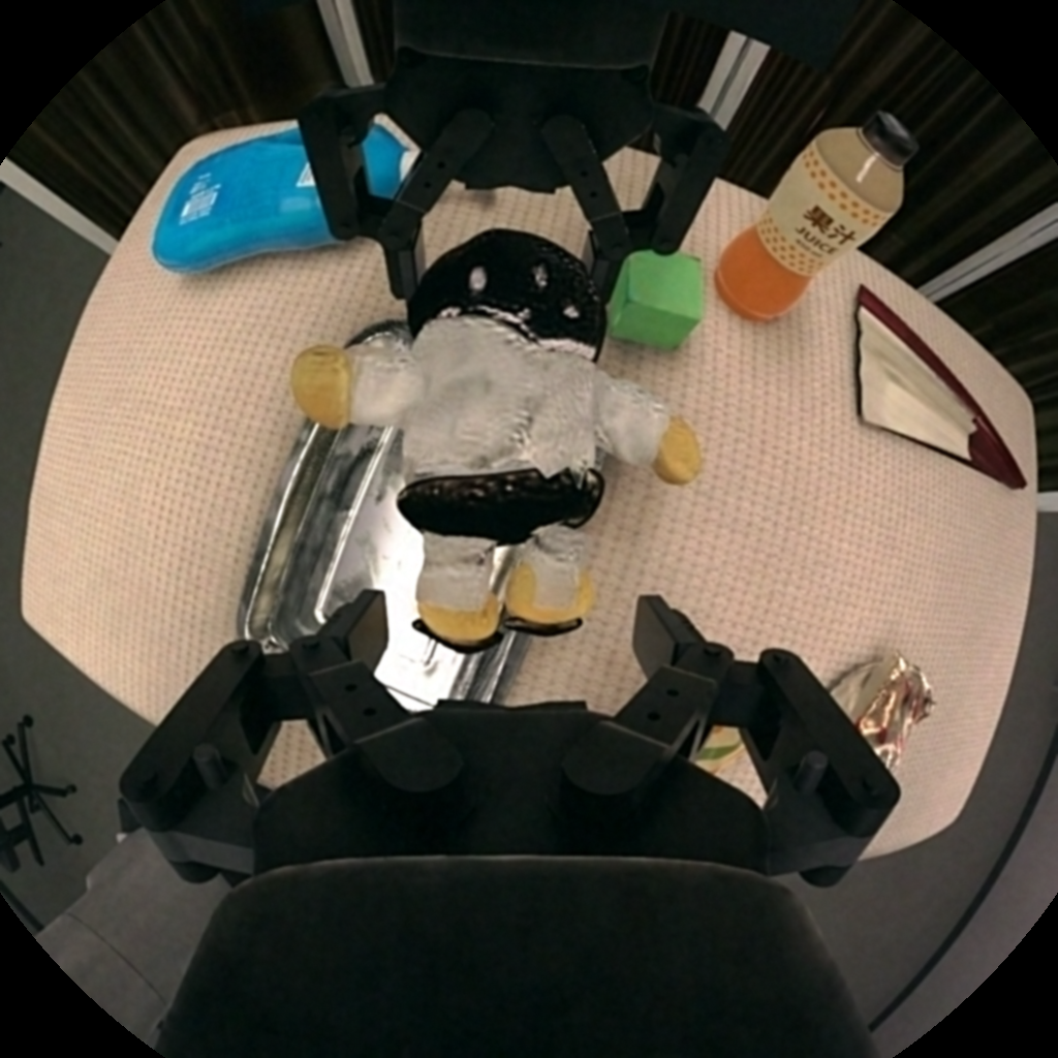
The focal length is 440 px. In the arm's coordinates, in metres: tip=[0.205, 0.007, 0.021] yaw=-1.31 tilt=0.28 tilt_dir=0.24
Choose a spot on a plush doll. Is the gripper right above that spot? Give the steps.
Plush doll: at (486, 335)
Going straight down, the gripper lands at: (511, 604)
Gap right in the image ~ -0.011 m
Gap up in the image ~ 0.095 m
Image right, in the arm's axes = (cos(yaw), sin(yaw)) = (cos(-1.31), sin(-1.31)) = (0.258, -0.966)
Image up, in the arm's axes = (-sin(yaw), cos(yaw)) = (0.966, 0.258)
Move = gap right * image right + gap up * image up = -0.011 * (0.258, -0.966) + 0.095 * (0.966, 0.258) = (0.089, 0.035) m
New position = tip + move = (0.205, 0.007) + (0.089, 0.035) = (0.294, 0.042) m
Length of the move = sqrt(0.089**2 + 0.035**2) = 0.096 m
Lined up (within 0.02 m)? 0.096 >= 0.02, so no
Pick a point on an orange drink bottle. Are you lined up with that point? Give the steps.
Orange drink bottle: at (810, 232)
Going straight down, the gripper lands at: (511, 604)
Gap right in the image ~ 0.166 m
Gap up in the image ~ 0.204 m
Image right, in the arm's axes = (cos(yaw), sin(yaw)) = (cos(-1.31), sin(-1.31)) = (0.258, -0.966)
Image up, in the arm's axes = (-sin(yaw), cos(yaw)) = (0.966, 0.258)
Move = gap right * image right + gap up * image up = 0.166 * (0.258, -0.966) + 0.204 * (0.966, 0.258) = (0.240, -0.108) m
New position = tip + move = (0.205, 0.007) + (0.240, -0.108) = (0.445, -0.101) m
Length of the move = sqrt(0.240**2 + (-0.108)**2) = 0.263 m
Lined up (within 0.02 m)? 0.263 >= 0.02, so no
